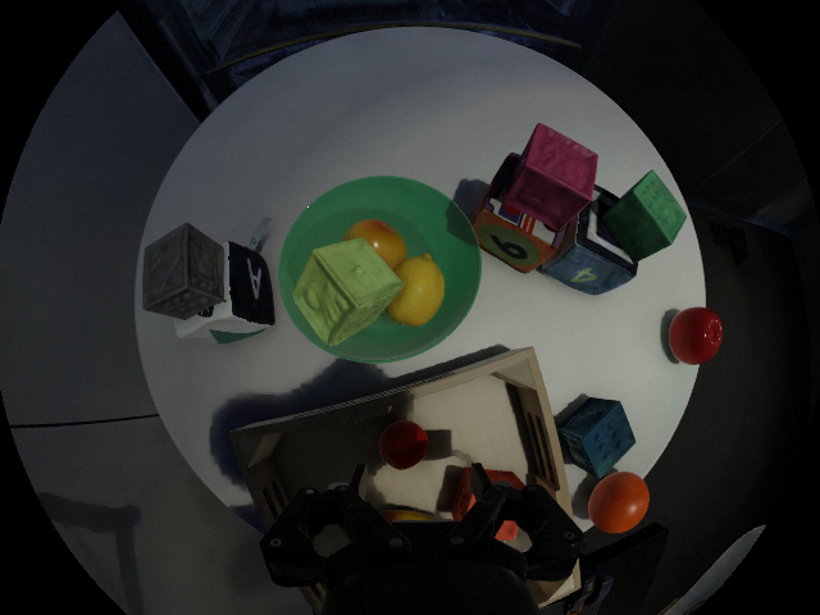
[INFO] sideways and up-down fingertip shift to the patterned toy block at (246, 296): 15.1 centimetres left, 13.0 centimetres up
[INFO] sideways and up-down fingertip shift to the yellow fruit at (422, 273): 0.3 centimetres right, 14.8 centimetres up
[INFO] sideways and up-down fingertip shift to the point at (281, 314): 14.1 centimetres left, 11.7 centimetres up
[INFO] sideways and up-down fingertip shift to the point at (641, 364): 27.5 centimetres right, 5.4 centimetres up
